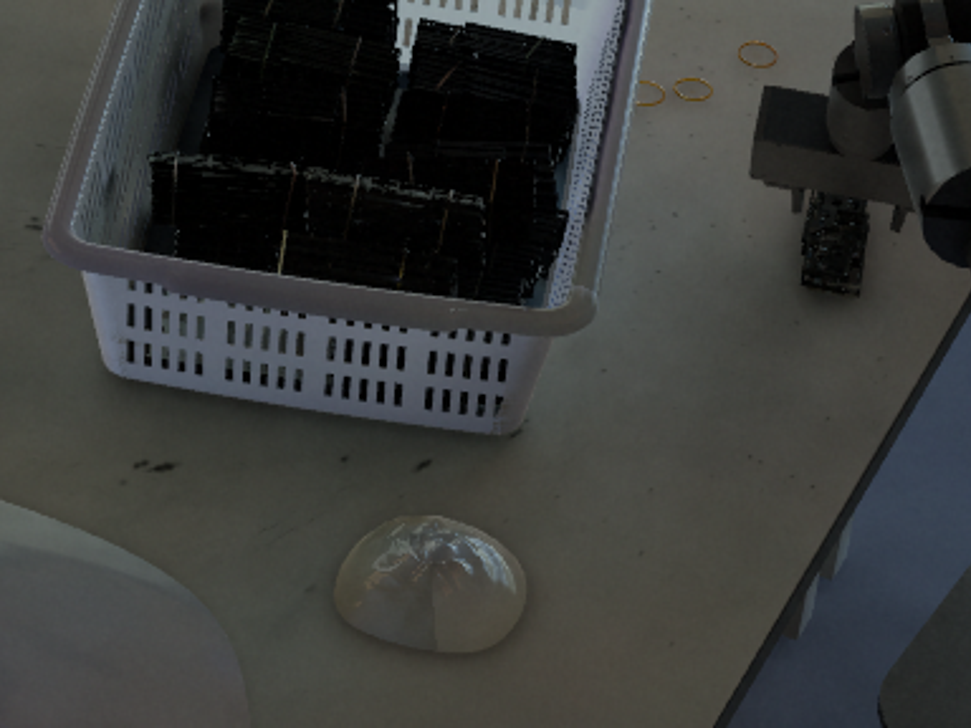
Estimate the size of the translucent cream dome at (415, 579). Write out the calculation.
True span ≈ 12.2 cm
Endpoints: (346, 556), (520, 614)
Span in pixels = √((520 − 346)² + (614 − 556)²) = 183 px
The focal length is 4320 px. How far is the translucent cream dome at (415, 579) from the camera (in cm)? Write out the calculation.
Distance = focal length × true span ÷ span in pixels = 4320 × 12.2 ÷ 183 = 288.0 cm
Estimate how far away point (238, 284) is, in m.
2.866
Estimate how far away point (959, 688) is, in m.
3.353
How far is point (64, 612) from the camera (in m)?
2.780
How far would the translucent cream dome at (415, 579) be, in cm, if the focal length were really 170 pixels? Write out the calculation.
Distance = focal length × true span ÷ span in pixels = 170 × 12.2 ÷ 183 = 11.3 cm
